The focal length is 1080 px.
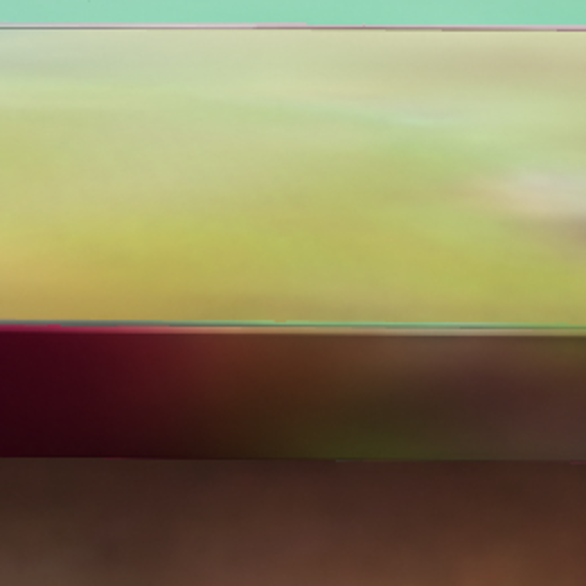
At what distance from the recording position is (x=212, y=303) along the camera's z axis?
0.255 m

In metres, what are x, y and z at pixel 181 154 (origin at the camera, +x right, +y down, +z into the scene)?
(-0.037, -0.047, 0.386)

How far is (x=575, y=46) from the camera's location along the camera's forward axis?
0.578 metres

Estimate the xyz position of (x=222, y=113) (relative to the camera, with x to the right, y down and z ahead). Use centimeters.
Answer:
(-2.7, -7.0, 44.5)

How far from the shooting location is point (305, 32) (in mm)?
640

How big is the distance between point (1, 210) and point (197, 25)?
0.354m

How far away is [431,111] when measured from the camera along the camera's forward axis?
439 millimetres

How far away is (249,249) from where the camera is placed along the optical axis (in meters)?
0.290

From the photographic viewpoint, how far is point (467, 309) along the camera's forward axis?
244 mm

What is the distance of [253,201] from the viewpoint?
0.330 meters

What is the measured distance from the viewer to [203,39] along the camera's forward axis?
24.54 inches

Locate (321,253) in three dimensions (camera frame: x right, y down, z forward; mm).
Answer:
(8, -10, 285)

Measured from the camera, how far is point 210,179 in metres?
0.355
